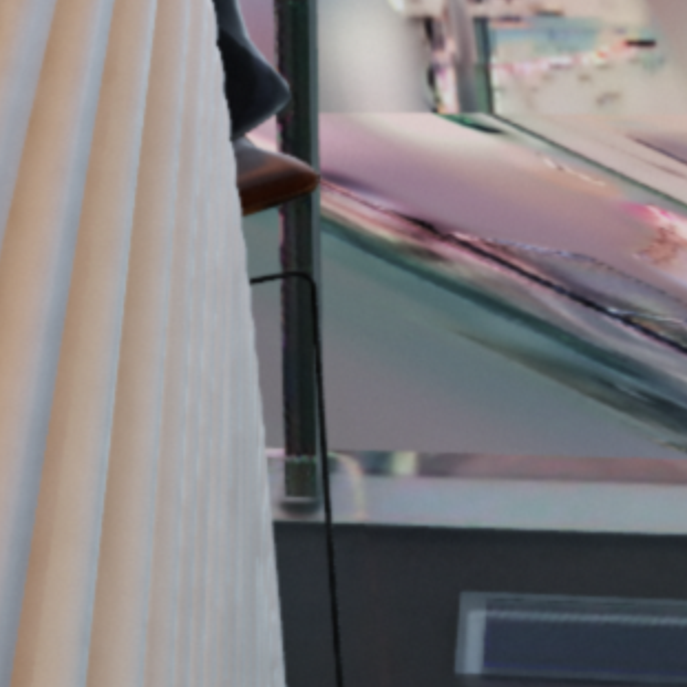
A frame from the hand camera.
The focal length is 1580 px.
Find the real distance, not the image one, between the surface at column 122, row 356 and the surface at column 173, row 12.
(1) 8 cm
(2) 26 cm
(3) 5 cm
(4) 15 cm
(3) 5 cm
Find the real distance, not the image one, between the surface at column 49, row 646 and the surface at column 146, row 107.
(1) 6 cm
(2) 15 cm
(3) 4 cm
(4) 9 cm
(1) 6 cm
Find the real distance, not the image one, between the surface at column 18, row 343 and the surface at column 118, row 617. [centimeters] No need to be exact.
2 cm.
How much more depth does the surface at column 146, row 107 have than the surface at column 18, row 343?
(1) 5 cm
(2) 3 cm
(2) 3 cm
